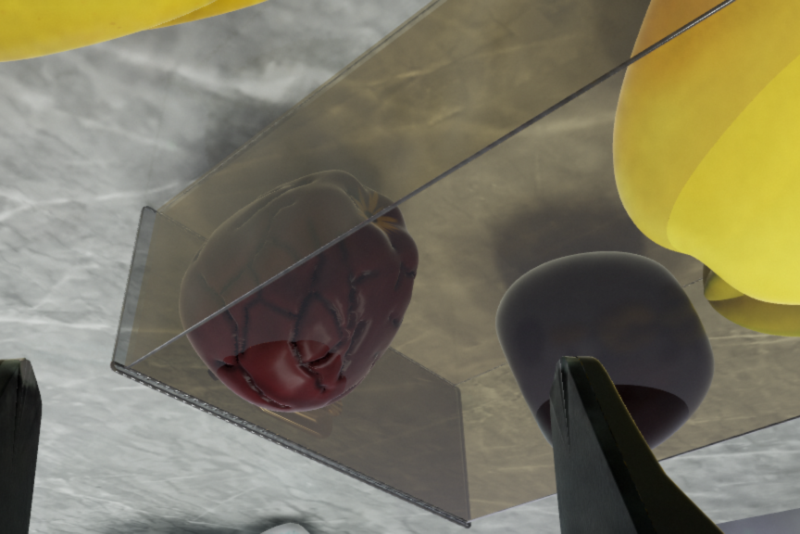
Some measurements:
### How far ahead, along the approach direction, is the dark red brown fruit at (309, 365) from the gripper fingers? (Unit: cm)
7.7 cm along the approach axis.

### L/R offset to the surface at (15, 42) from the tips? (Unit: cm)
Probably 4.5 cm to the left.

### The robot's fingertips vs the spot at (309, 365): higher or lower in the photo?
In the photo, the robot's fingertips appear lower than the spot at (309, 365).

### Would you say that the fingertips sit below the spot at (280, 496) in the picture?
No.

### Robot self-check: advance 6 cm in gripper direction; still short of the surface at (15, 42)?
no

